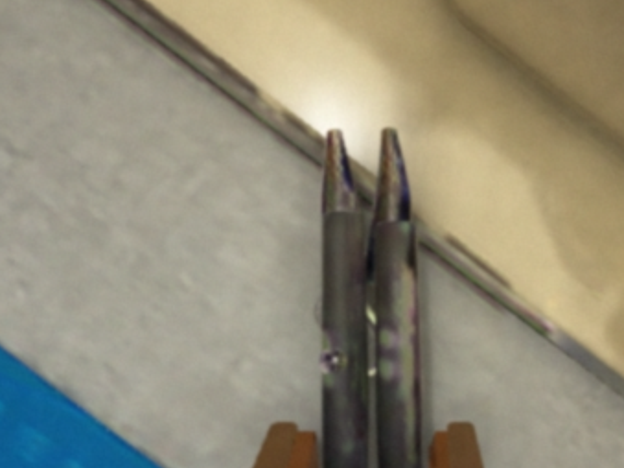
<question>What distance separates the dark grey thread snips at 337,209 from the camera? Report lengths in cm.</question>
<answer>11.7 cm.</answer>
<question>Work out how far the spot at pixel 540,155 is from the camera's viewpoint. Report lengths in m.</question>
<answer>0.130 m.</answer>
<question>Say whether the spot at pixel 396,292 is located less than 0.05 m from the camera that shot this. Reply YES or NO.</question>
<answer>NO.</answer>
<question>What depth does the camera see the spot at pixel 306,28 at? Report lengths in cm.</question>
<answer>14.0 cm.</answer>
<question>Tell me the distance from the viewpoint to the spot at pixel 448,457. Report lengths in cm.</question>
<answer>9.5 cm.</answer>
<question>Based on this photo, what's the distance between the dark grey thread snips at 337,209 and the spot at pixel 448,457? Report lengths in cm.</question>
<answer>4.7 cm.</answer>
